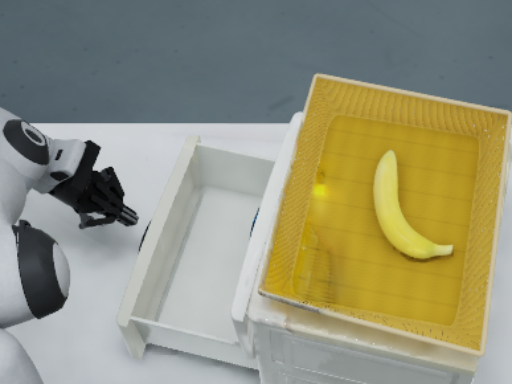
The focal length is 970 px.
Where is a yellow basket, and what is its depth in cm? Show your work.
Location: (446, 188)
Edge pixels: (284, 181), (498, 235)
Apparent size = √((498 - 284)² + (235 - 181)²) = 221 px
True size ≈ 33.2 cm
Depth = focal length · true size / apparent size = 970 · 33.2 / 221 = 145.7 cm
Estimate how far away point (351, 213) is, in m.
1.511
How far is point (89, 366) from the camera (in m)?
1.746
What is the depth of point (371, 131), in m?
1.595
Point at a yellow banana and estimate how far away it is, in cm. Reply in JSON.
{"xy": [384, 211], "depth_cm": 146.9}
